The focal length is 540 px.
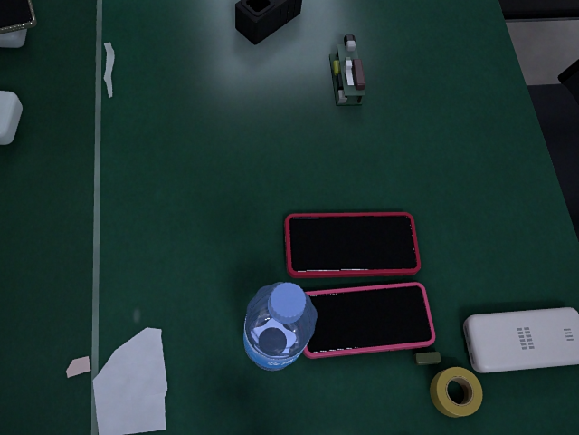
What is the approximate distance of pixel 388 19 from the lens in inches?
33.48

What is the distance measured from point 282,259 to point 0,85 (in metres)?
0.46

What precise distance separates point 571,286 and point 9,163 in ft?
2.43

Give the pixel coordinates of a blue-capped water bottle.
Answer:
[274, 350]

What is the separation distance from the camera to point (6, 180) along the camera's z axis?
2.253ft

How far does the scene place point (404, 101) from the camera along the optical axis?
0.79 m

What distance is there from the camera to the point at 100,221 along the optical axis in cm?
67.6

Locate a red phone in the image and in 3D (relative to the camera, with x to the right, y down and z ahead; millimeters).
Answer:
(359,248), at (88, 39, 676)

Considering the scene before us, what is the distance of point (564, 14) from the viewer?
1010 mm

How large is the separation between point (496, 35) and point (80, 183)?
66.5cm

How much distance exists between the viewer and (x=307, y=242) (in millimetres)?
673

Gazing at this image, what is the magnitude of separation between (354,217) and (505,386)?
0.27 metres

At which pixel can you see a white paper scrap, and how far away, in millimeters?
[117,385], 599 millimeters

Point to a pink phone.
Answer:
[366,328]

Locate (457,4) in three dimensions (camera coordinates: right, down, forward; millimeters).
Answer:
(273, -346, 876)

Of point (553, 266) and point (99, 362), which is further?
point (553, 266)

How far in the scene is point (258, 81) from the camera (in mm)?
782

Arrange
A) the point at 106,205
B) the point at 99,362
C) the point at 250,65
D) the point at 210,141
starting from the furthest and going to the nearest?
the point at 250,65, the point at 210,141, the point at 106,205, the point at 99,362

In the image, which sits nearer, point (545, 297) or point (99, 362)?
point (99, 362)

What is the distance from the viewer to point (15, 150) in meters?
0.70

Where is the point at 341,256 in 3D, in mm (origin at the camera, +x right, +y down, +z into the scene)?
(65, 49, 669)
